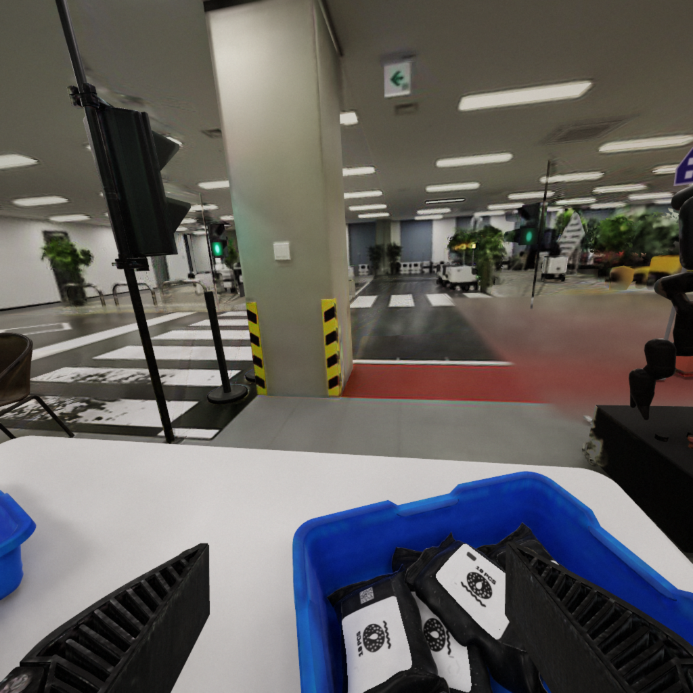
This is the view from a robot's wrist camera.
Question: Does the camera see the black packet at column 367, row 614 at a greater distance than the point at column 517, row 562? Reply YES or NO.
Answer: YES

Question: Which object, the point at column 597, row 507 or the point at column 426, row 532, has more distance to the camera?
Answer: The point at column 597, row 507

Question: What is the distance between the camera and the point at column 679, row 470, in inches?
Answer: Roughly 43.9 inches

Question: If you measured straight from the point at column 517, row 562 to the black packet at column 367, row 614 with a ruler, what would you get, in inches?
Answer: Roughly 9.6 inches

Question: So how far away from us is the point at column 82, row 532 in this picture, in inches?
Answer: Roughly 17.3 inches

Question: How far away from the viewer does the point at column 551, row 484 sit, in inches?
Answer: Roughly 14.8 inches

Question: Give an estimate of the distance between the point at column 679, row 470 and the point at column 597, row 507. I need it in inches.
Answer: Roughly 43.5 inches

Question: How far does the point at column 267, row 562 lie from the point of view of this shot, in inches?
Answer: Roughly 15.0 inches

